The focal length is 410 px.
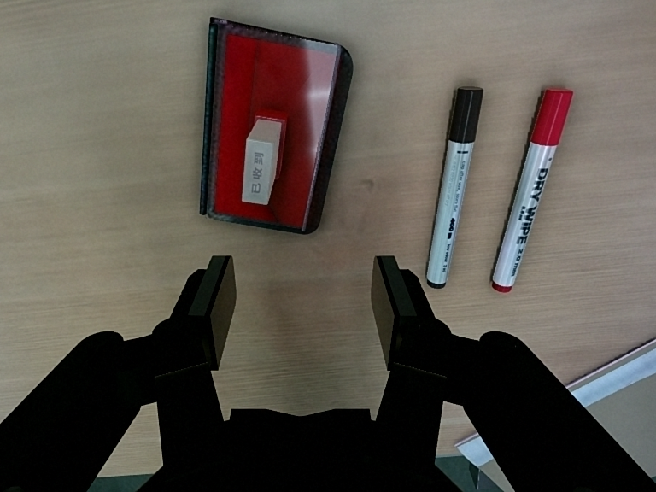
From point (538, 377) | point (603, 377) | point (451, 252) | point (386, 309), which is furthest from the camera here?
point (603, 377)

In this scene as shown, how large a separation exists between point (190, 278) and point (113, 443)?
0.055 metres

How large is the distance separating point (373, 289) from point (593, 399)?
361 millimetres

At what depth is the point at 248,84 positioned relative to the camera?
0.821 feet

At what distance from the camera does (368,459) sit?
7.4 cm

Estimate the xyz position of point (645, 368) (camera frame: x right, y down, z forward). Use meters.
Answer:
(0.282, 0.109, 0.383)

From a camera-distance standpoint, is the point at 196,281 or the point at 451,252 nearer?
the point at 196,281

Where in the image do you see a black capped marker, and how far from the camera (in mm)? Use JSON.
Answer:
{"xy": [452, 183], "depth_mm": 280}

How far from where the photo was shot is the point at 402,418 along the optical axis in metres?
0.083

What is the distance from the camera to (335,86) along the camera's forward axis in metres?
0.254

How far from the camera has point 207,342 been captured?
12.2 centimetres

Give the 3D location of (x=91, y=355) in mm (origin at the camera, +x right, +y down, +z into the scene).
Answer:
(-60, 28, 101)

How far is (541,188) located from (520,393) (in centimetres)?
22.6

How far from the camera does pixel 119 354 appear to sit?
10.3cm

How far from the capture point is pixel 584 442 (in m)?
0.086

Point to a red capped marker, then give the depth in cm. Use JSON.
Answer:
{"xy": [526, 190], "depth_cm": 28.7}

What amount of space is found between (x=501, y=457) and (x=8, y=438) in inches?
4.38

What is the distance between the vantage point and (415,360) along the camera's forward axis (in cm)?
10.4

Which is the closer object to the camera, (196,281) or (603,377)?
(196,281)
